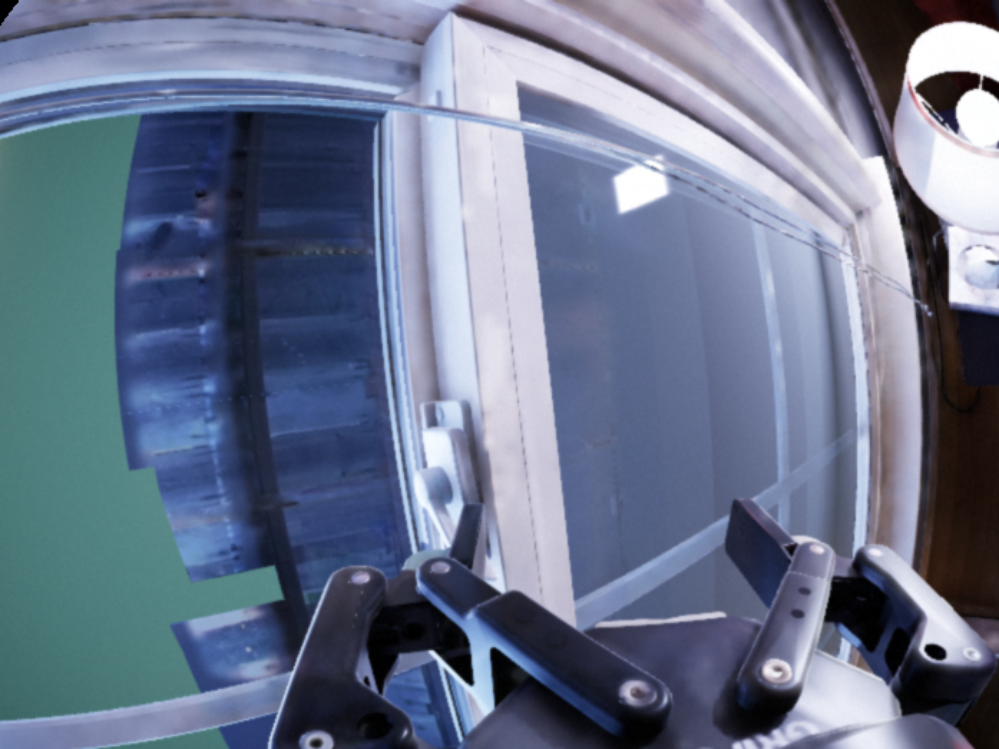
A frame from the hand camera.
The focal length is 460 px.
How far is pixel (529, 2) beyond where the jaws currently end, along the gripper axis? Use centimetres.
Around 4.2 centimetres forward.
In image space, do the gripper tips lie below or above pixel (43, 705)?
In the picture, the gripper tips are above pixel (43, 705).
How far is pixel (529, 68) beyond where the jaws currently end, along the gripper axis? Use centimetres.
Around 5.9 centimetres forward.
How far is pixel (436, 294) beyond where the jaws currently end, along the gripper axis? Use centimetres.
Around 3.2 centimetres forward.
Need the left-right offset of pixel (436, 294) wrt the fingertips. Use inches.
Around 2.5 inches left.
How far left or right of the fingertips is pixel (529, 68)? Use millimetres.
26 millimetres left or so.
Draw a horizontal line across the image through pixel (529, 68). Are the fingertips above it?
Nope.
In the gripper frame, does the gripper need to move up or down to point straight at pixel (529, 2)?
It's up in the gripper's frame.
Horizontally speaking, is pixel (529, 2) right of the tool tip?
nope
